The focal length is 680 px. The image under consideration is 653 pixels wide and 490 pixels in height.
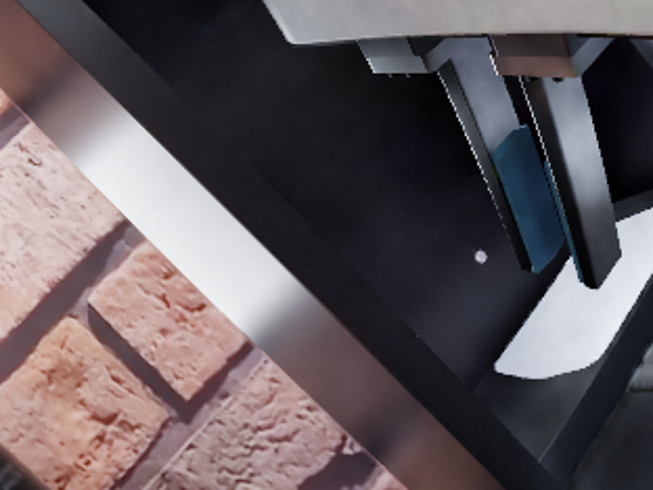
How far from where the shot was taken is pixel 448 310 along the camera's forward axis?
316mm

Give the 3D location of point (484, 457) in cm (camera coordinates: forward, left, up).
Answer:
(21.0, -5.2, -6.8)

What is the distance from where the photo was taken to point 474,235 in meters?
0.330

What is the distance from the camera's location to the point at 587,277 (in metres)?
0.225

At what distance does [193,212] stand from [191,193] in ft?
0.042

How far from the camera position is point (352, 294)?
8.14 inches

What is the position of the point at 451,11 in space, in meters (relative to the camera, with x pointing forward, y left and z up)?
(0.168, -0.032, 0.060)

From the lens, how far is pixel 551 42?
156 mm

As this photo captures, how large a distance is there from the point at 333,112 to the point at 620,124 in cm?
14.2

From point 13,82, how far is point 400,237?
0.184 metres

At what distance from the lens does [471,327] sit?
1.045 ft

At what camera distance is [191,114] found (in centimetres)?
20.2

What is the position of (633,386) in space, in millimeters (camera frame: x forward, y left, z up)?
(242, -119, -52)

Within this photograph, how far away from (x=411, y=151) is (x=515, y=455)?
6.42 inches

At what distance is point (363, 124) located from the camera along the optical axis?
322mm

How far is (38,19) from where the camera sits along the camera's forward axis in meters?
0.192
